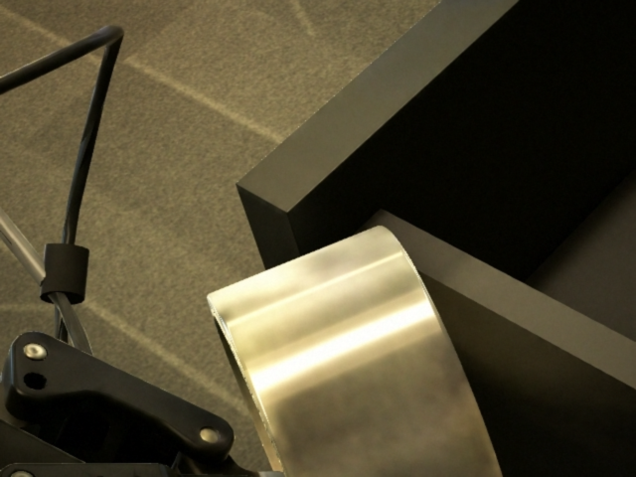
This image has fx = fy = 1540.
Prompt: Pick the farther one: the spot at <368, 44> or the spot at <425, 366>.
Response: the spot at <368, 44>

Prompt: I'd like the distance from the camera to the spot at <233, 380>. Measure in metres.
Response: roughly 1.423 m

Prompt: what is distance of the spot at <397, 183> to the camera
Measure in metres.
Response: roughly 0.439 m

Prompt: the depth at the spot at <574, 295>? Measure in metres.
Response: roughly 0.510 m

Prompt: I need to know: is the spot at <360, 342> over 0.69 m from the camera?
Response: no

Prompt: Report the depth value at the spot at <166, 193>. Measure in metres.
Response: roughly 1.608 m

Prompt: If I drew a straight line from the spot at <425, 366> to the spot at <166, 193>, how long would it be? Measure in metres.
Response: roughly 1.261 m

